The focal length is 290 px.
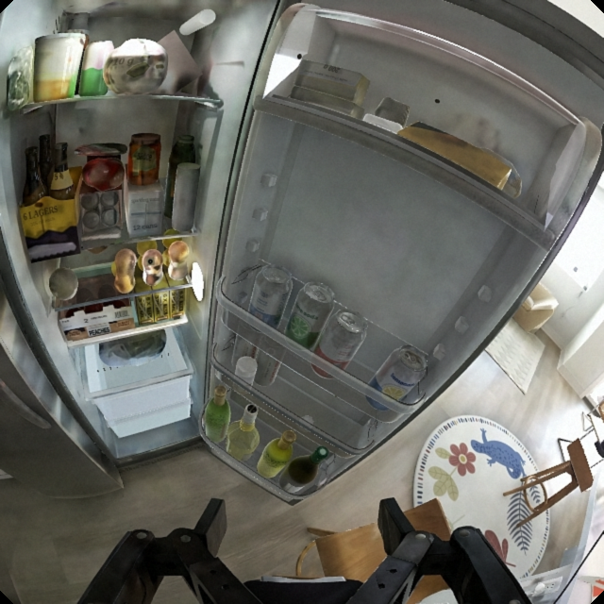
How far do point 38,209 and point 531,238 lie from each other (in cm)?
76.6

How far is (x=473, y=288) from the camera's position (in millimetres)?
391

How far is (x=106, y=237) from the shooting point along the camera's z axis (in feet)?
1.767

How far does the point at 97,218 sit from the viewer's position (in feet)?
1.777

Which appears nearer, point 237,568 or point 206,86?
point 206,86

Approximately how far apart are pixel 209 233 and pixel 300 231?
0.246 meters

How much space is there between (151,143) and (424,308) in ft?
2.104

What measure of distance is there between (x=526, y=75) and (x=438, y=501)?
1.037 m

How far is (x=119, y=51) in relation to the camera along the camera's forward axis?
11.58 inches

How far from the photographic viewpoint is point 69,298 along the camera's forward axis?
1.897 feet

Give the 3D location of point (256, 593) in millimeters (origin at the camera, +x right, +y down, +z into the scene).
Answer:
(-15, 98, 61)

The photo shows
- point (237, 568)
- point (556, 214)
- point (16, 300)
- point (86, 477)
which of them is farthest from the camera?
point (237, 568)

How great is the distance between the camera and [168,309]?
85.7cm

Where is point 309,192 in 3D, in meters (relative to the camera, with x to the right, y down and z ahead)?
(0.012, -0.180, 0.447)

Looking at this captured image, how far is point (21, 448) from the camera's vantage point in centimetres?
44.0

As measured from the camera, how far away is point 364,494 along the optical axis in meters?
1.304

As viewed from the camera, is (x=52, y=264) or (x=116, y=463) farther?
(x=116, y=463)
